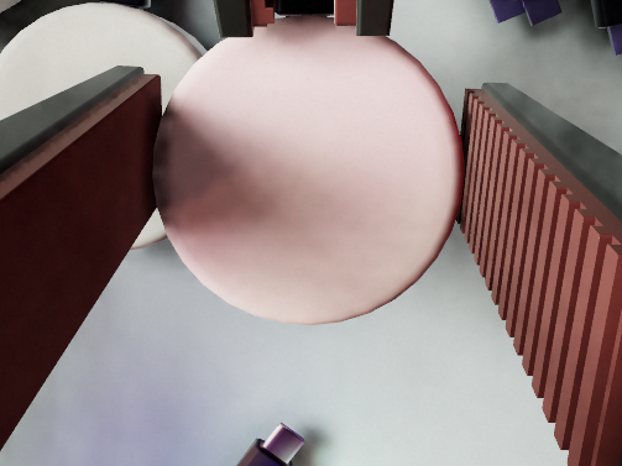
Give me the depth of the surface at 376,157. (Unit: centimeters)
approximately 11.4 cm
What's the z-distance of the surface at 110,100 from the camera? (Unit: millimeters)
approximately 100 mm
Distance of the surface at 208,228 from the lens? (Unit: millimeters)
approximately 117 mm
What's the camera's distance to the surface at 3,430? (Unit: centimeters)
approximately 6.6 cm
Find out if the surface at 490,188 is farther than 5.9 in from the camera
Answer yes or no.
no
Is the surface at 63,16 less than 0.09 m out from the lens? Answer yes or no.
no
